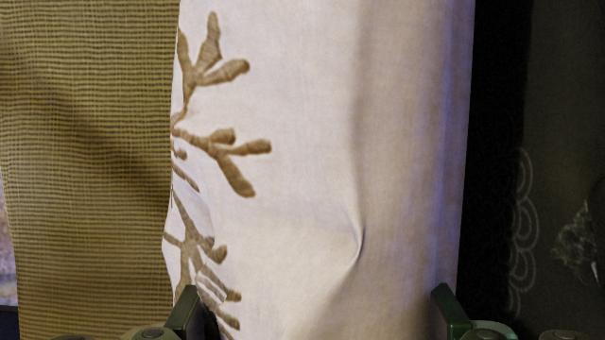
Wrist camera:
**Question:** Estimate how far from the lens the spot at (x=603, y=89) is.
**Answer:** 22.3 cm

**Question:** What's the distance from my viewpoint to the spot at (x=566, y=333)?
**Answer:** 14.8 cm

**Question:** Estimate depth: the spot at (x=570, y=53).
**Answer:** 23.0 cm

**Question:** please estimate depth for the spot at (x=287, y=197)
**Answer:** 15.7 cm

